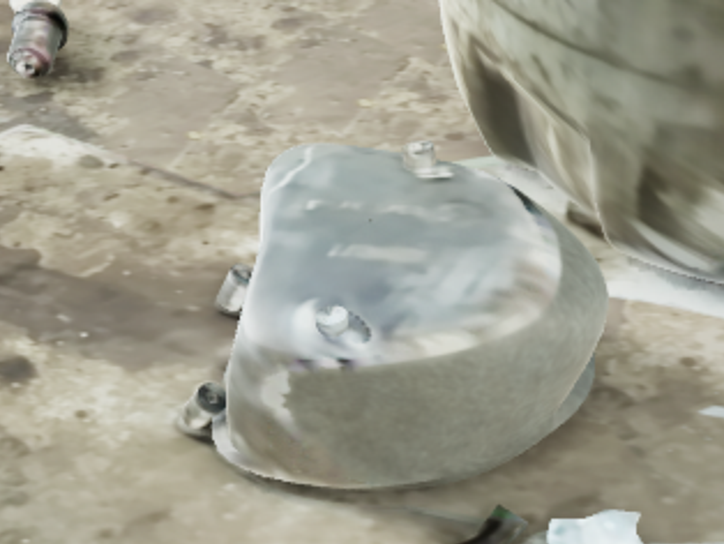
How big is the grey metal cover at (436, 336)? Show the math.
Real span ≈ 17.9 cm
Opposite edges: (228, 272), (592, 384)
Span in the image = sqrt((592 - 228)^2 + (384 - 272)^2) = 381 px
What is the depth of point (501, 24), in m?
0.841
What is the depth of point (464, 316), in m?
0.724
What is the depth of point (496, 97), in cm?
90.2
